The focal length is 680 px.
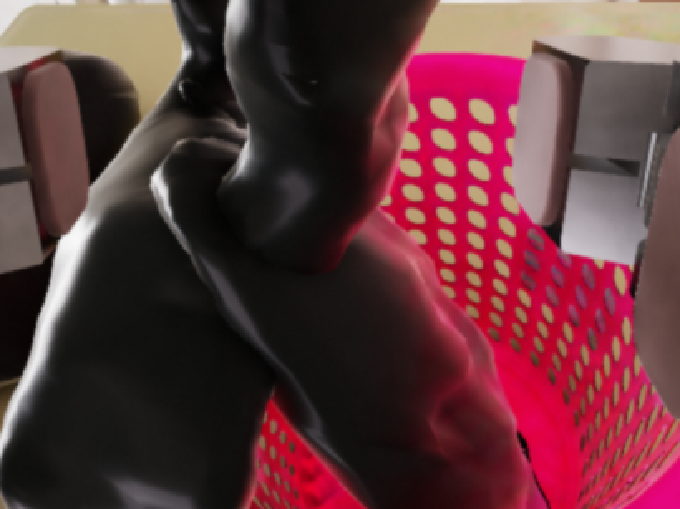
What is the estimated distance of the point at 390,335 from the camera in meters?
0.233

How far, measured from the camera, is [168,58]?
33.76 inches

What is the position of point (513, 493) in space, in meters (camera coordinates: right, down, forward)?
(0.077, 0.107, 0.303)

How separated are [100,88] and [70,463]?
0.520 m

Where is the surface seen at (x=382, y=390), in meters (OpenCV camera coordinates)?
(0.014, 0.046, 0.226)

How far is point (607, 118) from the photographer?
11.2 centimetres

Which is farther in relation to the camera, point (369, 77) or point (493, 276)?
point (493, 276)

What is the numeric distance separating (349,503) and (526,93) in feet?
1.315

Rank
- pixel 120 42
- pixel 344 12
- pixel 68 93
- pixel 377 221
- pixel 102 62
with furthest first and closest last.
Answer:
pixel 120 42 > pixel 102 62 > pixel 377 221 > pixel 344 12 > pixel 68 93

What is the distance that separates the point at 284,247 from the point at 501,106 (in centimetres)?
22.1

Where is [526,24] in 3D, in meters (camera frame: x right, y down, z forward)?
(0.208, -0.257, 0.777)

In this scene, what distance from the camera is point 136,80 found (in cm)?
84.1

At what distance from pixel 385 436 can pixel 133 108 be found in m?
0.553

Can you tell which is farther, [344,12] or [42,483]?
[42,483]

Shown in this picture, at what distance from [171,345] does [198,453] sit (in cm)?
3.3

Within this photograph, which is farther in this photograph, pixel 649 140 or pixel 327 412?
pixel 327 412

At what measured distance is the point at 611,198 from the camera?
0.378ft

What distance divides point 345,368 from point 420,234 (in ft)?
1.355

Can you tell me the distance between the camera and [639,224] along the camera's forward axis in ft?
0.375

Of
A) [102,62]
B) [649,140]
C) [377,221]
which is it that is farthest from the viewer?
[102,62]

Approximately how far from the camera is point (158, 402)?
0.201 m

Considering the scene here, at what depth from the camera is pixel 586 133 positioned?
0.114 meters

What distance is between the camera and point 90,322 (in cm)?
20.9
